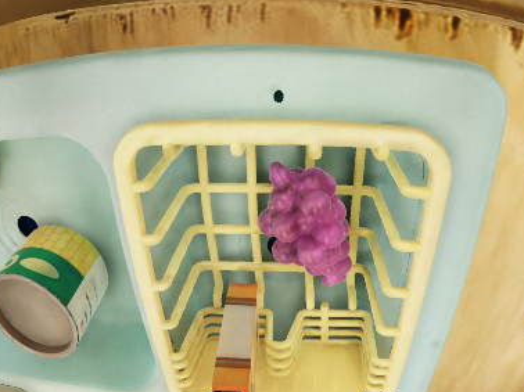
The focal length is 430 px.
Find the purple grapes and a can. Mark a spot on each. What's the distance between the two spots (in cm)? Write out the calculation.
Purple grapes: pixel (311, 243), depth ≈ 18.6 cm
Can: pixel (61, 255), depth ≈ 21.9 cm
Offset across the image ≈ 14.3 cm
Depth offset = 21.9 − 18.6 = 3.3 cm
Total distance = √(offset across the image² + depth offset²) = √(14.3² + 3.3²) = 14.7 cm
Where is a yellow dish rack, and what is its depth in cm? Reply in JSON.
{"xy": [338, 387], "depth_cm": 23.4}
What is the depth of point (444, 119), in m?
0.146
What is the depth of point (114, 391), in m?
0.236
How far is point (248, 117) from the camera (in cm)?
14.7
